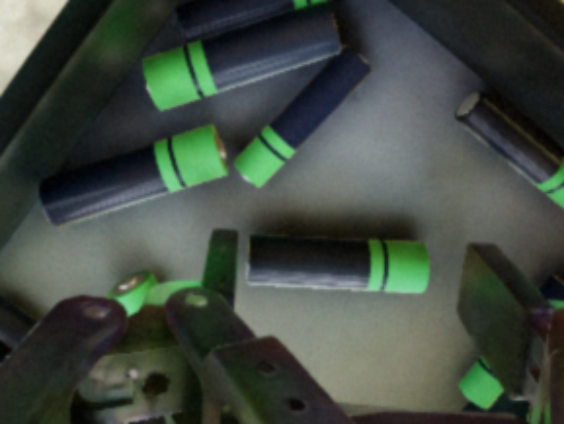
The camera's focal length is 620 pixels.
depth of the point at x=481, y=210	0.184 metres
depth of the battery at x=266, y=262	0.170 metres
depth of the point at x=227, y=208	0.179 metres
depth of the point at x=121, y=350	0.113 metres
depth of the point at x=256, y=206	0.179 metres
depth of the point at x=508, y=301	0.143 metres
